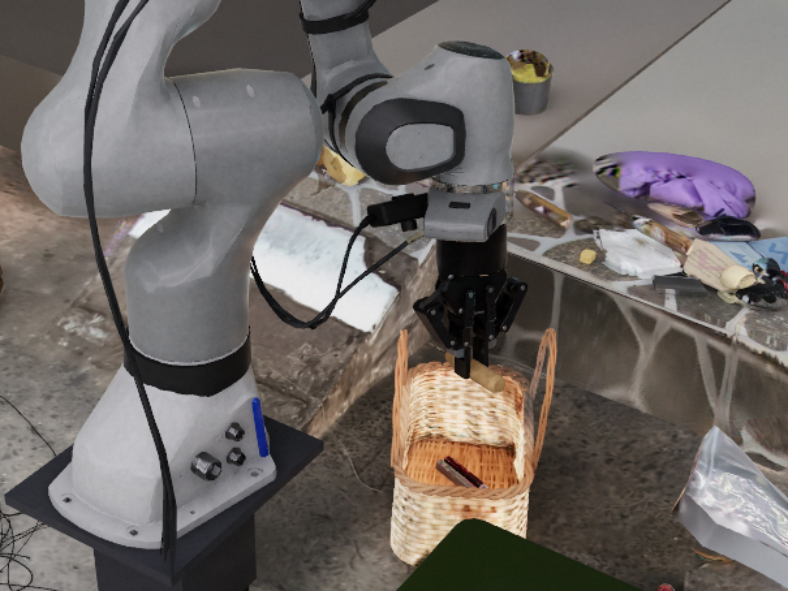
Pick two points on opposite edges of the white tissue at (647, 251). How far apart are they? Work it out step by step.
Physical size ≈ 8.9 cm
Opposite edges: (603, 251), (672, 251)
Apparent size = 672 − 603 = 69 px
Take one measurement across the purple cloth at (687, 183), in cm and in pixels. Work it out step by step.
Physical size ≈ 21.8 cm
Opposite edges: (594, 161), (755, 199)
Apparent size = √((755 − 594)² + (199 − 161)²) = 165 px
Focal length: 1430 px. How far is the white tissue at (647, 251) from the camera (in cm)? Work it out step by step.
Distance from the camera = focal length × physical size / apparent size = 1430 × 8.9 / 69 = 184.4 cm
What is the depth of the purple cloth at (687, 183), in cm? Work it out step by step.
Distance from the camera = focal length × physical size / apparent size = 1430 × 21.8 / 165 = 188.9 cm
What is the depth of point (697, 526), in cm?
143.7
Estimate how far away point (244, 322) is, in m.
1.32
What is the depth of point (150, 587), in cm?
140.8
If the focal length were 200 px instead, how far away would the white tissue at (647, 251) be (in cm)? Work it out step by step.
Distance from the camera = focal length × physical size / apparent size = 200 × 8.9 / 69 = 25.8 cm
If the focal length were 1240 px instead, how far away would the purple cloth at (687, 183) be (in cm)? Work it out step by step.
Distance from the camera = focal length × physical size / apparent size = 1240 × 21.8 / 165 = 163.8 cm
